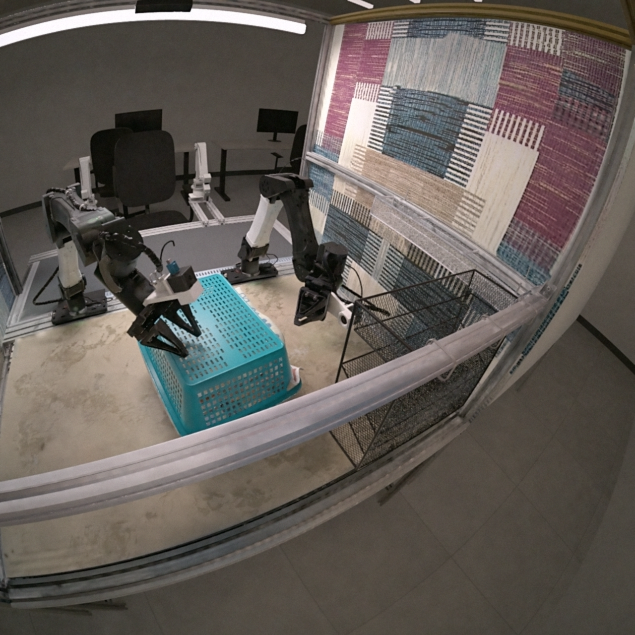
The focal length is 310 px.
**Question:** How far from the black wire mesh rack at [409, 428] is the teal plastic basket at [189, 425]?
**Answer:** 0.382 m

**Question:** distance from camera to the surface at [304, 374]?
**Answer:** 0.783 m

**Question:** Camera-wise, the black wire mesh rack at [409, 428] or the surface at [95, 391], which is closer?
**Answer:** the black wire mesh rack at [409, 428]

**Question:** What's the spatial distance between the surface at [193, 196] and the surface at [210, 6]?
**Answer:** 1.023 m

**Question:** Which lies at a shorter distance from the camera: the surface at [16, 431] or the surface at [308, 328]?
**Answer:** the surface at [16, 431]

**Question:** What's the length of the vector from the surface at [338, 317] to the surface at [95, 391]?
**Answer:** 0.615 m

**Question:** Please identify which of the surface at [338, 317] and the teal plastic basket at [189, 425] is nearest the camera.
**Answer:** the teal plastic basket at [189, 425]

